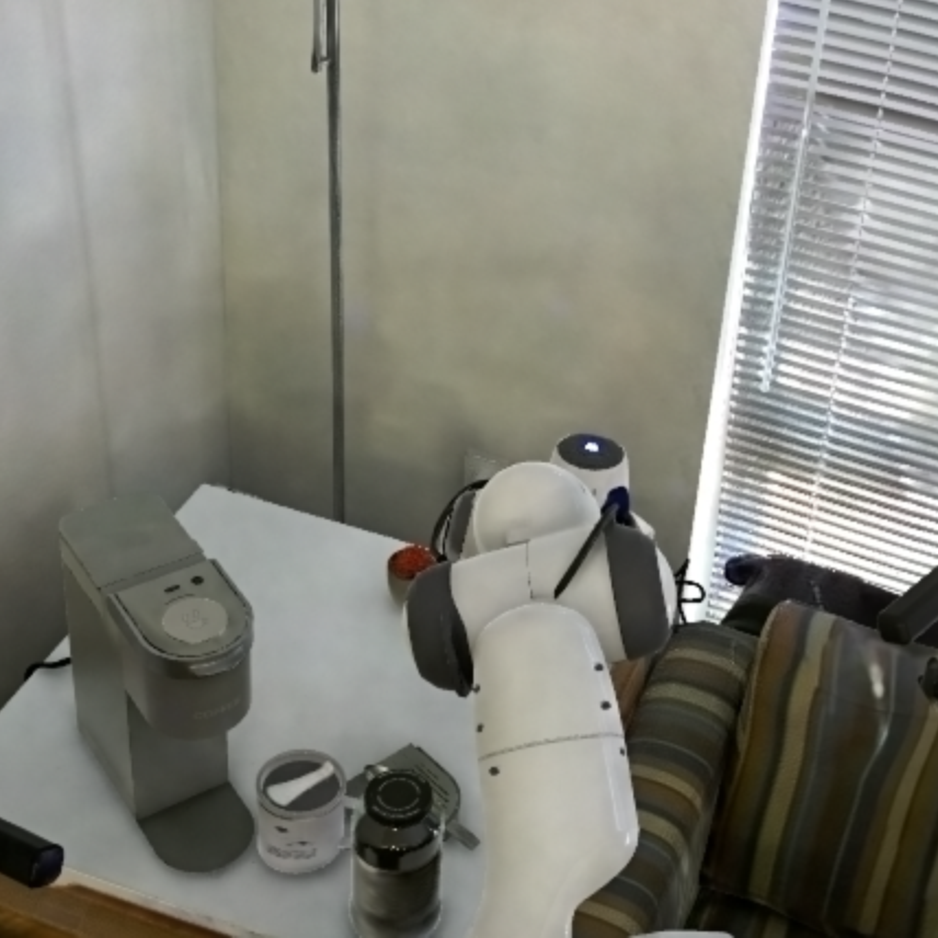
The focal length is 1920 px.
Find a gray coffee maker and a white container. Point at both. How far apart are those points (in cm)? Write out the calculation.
Gray coffee maker: pixel (158, 717), depth ≈ 187.3 cm
White container: pixel (296, 851), depth ≈ 197.1 cm
Gap across the image ≈ 19.5 cm
Depth gap = 197.1 − 187.3 = 9.8 cm
Total distance = √(gap across the image² + depth gap²) = √(19.5² + 9.8²) = 21.8 cm
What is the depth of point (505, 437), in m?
2.834
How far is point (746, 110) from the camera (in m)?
2.434
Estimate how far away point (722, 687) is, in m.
2.353
